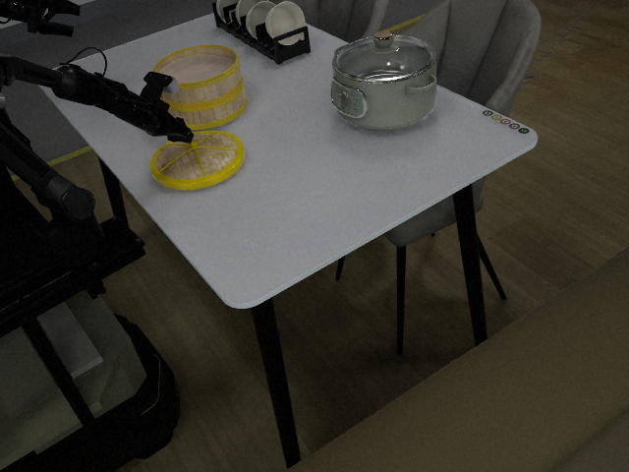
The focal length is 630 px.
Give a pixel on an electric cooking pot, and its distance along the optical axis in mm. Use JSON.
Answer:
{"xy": [360, 110], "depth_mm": 1390}

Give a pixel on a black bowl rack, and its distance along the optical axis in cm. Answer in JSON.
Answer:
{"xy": [270, 47], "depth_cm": 178.2}

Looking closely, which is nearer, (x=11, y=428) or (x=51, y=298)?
(x=51, y=298)

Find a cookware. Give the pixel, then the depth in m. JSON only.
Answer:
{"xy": [403, 51], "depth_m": 1.387}

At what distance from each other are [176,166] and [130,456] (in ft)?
2.665

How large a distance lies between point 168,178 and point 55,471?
806mm

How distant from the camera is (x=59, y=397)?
150.3cm

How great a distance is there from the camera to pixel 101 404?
58.99 inches

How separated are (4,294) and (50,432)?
0.428m

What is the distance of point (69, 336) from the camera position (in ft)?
5.319

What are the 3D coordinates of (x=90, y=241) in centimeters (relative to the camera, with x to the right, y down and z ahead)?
(-42.4, 1.0, 119.0)

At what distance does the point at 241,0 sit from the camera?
1854 millimetres

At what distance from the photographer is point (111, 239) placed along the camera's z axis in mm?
1252

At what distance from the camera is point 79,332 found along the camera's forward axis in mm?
1628

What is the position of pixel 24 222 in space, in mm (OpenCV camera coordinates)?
(-641, -29, 1385)

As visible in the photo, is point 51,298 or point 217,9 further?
point 217,9

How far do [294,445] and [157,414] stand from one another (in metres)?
0.416

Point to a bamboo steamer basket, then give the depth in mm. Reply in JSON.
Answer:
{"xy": [199, 89], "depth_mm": 1468}

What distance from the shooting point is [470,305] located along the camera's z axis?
1.735m

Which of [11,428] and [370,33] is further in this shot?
[370,33]

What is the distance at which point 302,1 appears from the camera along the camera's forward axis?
6.757 feet
